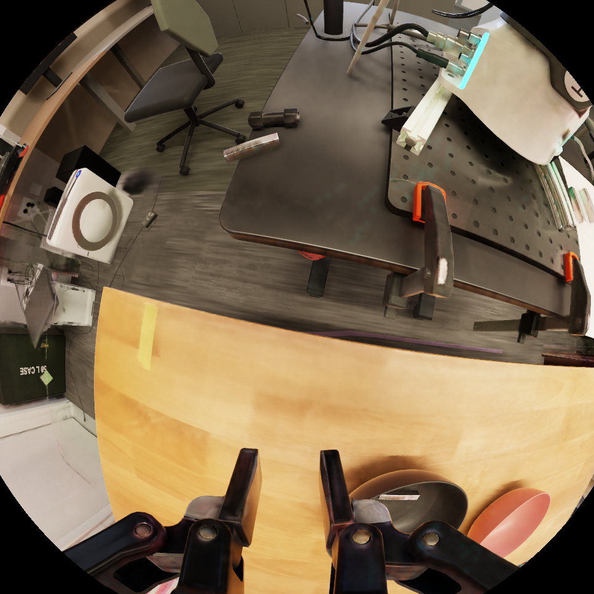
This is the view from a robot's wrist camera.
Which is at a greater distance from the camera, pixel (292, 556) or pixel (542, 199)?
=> pixel (292, 556)
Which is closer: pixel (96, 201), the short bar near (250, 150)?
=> short bar near (250, 150)
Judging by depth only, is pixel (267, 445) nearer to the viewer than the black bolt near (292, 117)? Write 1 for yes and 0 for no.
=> 0
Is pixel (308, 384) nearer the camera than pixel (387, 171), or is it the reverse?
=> pixel (387, 171)
